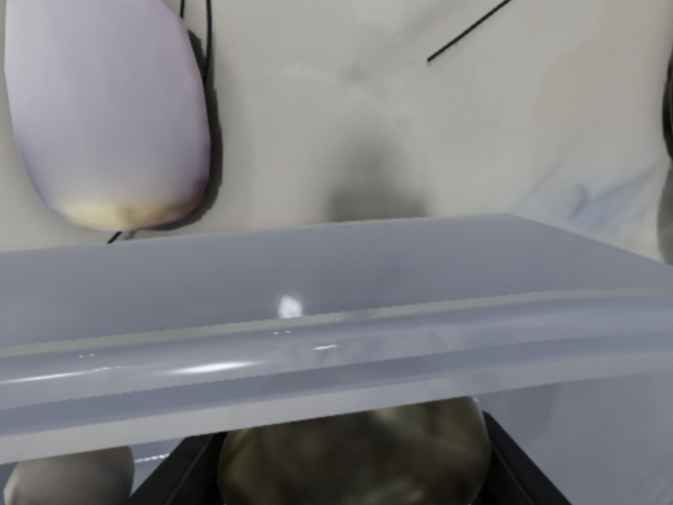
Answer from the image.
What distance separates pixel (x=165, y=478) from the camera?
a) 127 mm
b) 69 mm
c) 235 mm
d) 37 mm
b
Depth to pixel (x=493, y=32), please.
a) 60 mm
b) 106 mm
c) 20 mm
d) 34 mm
b
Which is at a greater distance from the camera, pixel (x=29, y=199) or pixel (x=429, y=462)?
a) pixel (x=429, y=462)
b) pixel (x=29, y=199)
b
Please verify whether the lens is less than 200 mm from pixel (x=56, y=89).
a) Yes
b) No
a
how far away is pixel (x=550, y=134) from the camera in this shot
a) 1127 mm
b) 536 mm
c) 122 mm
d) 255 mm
c
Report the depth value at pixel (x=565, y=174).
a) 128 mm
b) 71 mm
a
